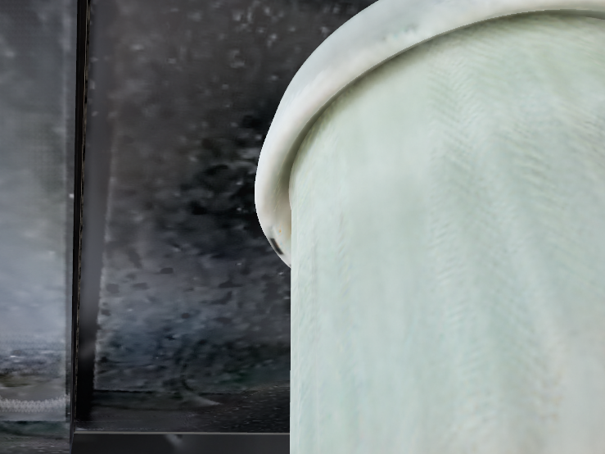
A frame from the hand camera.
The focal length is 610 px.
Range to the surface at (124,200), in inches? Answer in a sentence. The camera is separated from the surface at (124,200) by 11.1 inches.
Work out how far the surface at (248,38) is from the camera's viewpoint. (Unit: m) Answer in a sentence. The range from the camera to the surface at (248,38) is 0.217 meters.
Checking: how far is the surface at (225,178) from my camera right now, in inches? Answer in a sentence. Relative to the camera, the surface at (225,178) sits at a depth of 10.9 inches.
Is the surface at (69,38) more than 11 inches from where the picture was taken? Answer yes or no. No
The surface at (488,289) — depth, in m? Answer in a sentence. The surface at (488,289) has a depth from the camera of 0.075 meters.
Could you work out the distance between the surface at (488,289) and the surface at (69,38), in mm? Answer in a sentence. Going straight from the surface at (488,289) to the surface at (69,38) covers 161 millimeters.
